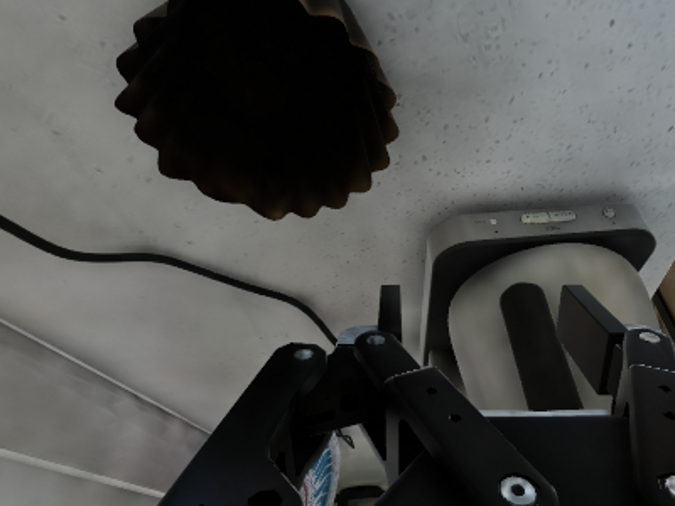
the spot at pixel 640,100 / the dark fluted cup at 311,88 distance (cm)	20.3
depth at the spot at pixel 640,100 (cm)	25.3
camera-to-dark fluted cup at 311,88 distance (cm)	25.6
